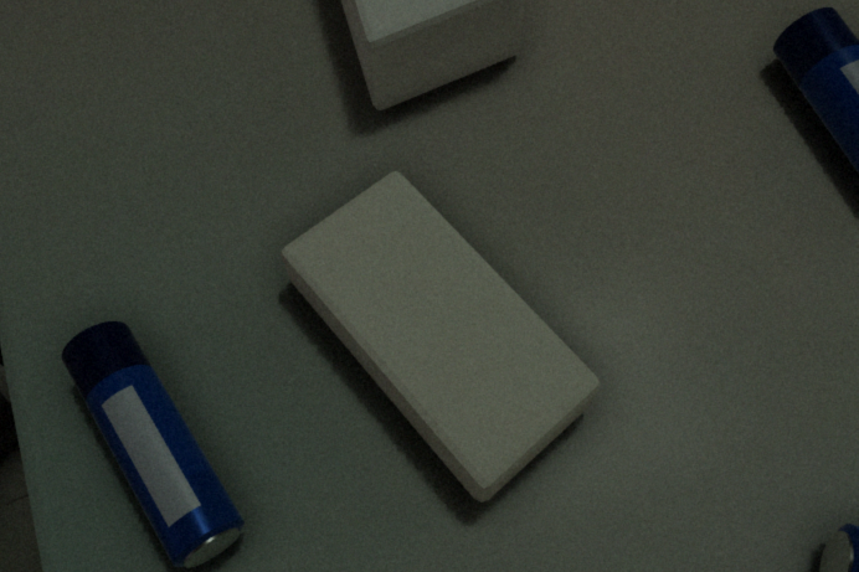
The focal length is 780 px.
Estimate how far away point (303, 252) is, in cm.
15.4
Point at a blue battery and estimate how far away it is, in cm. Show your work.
Pixel: (132, 382)
Edges: (90, 326), (215, 555)
Size in the image = √((215 − 90)² + (555 − 326)²) = 261 px
Physical size ≈ 5.0 cm
Distance = focal length × physical size / size in the image = 780 × 5.0 / 261 = 14.9 cm
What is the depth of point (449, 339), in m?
0.144
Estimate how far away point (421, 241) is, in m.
0.153
